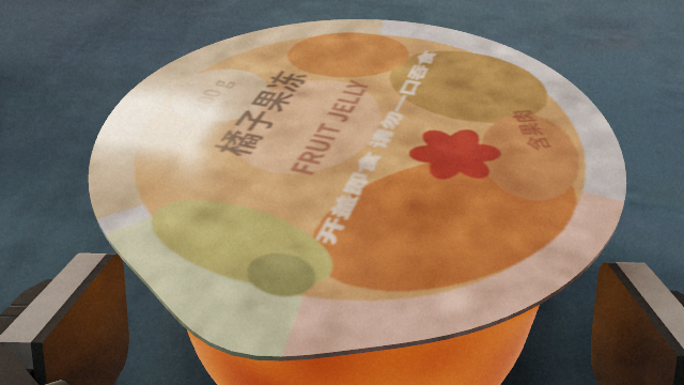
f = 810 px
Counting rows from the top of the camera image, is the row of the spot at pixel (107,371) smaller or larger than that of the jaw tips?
The row number is larger for the spot at pixel (107,371).
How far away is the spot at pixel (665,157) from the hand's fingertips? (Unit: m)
About 0.119 m from the spot at pixel (665,157).
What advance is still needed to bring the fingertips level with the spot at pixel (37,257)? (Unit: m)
That'd be 0.041 m.
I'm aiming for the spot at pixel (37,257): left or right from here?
Confirmed: left.
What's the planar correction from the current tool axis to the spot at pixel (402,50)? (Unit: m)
Shift 0.008 m right and 0.043 m up.
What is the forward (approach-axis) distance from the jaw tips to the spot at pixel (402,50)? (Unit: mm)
About 24 mm, forward only.
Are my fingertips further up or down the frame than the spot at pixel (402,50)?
In the frame, the fingertips appear further down.
